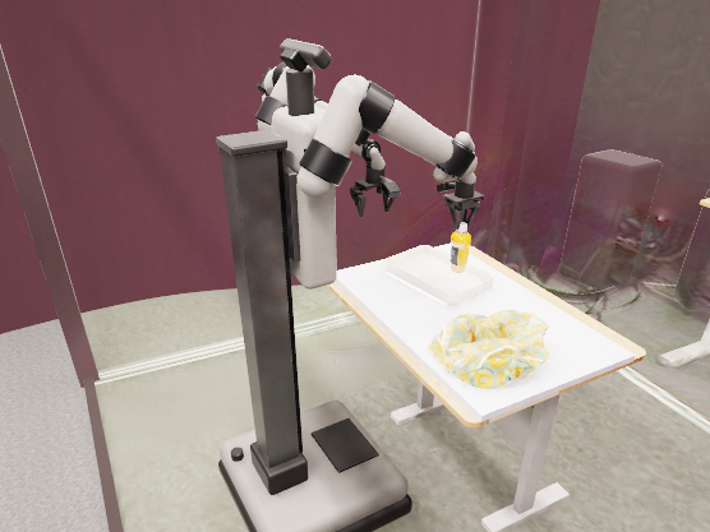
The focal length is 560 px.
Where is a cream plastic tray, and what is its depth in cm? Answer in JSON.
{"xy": [425, 273], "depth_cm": 185.5}
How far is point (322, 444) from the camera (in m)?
1.846
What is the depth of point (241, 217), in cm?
125.2
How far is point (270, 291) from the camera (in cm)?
137.7
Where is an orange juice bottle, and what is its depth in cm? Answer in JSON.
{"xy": [460, 260], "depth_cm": 169.8}
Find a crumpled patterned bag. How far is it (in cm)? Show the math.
Pixel: (517, 345)
Endpoints: (429, 349), (547, 349)
Size in pixels = 547 - 429 = 118 px
Actual size ~ 29.3 cm
Distance from the camera = focal length * actual size / size in pixels = 560 * 29.3 / 118 = 139.1 cm
